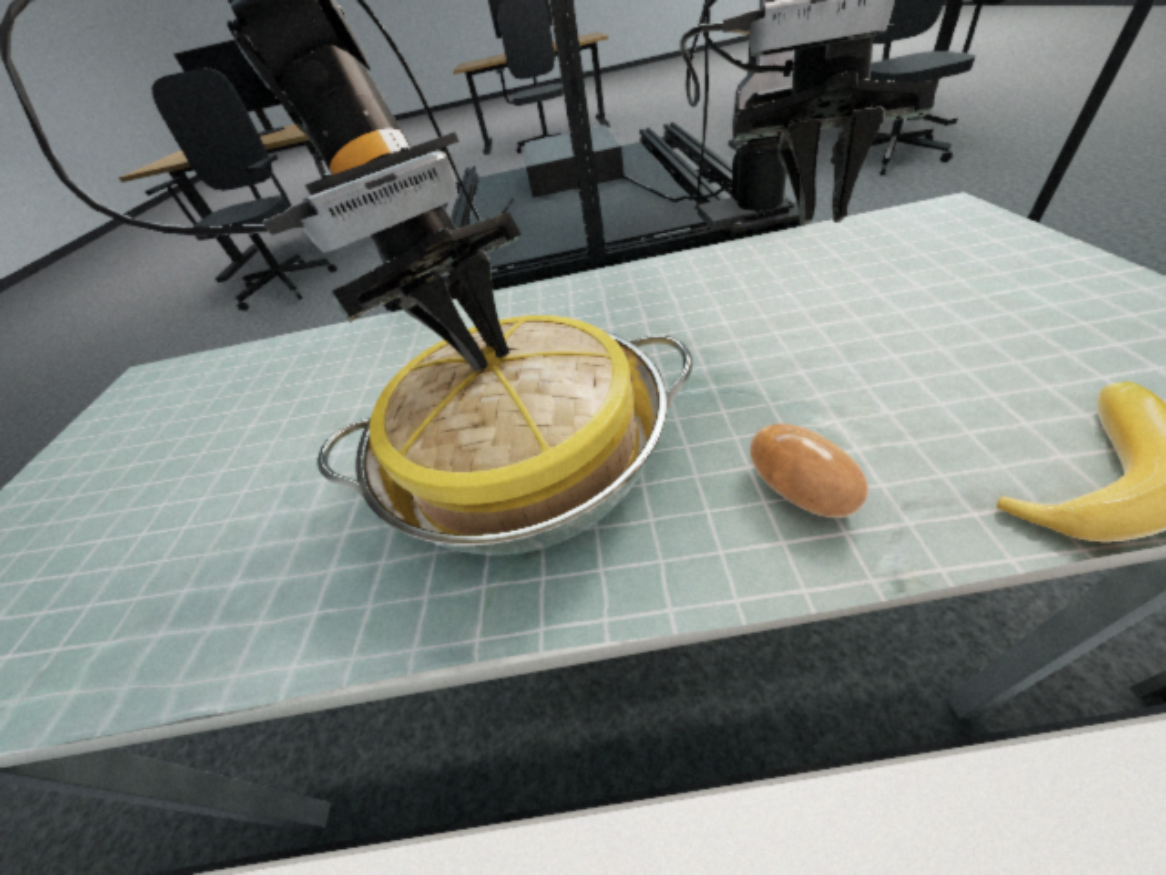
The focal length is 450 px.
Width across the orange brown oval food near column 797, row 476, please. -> 5.4cm
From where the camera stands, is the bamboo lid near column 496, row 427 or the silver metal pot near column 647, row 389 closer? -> the bamboo lid
